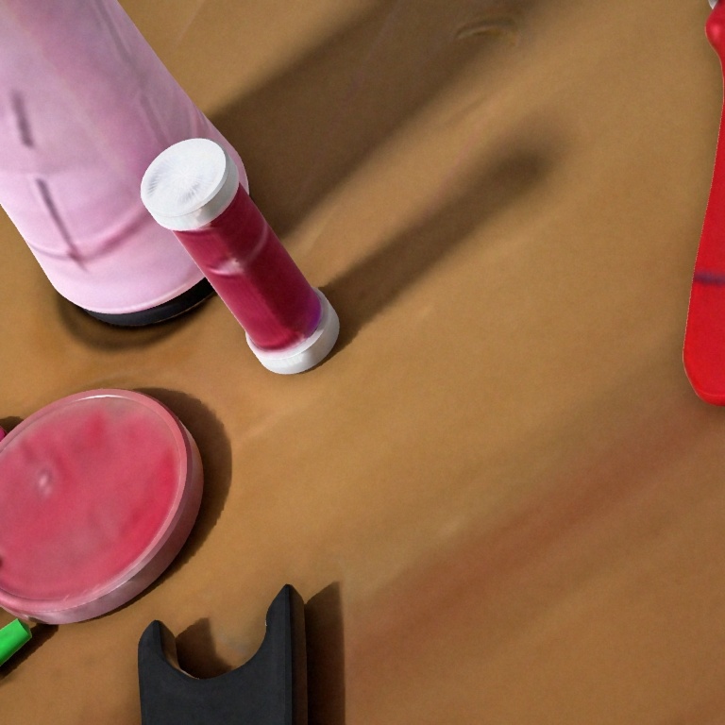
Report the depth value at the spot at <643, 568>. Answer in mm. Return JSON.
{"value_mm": 460}
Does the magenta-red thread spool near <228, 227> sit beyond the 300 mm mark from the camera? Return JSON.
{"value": true}
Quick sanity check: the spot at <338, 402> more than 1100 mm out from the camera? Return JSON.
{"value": false}
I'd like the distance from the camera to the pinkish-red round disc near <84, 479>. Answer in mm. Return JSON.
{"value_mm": 516}
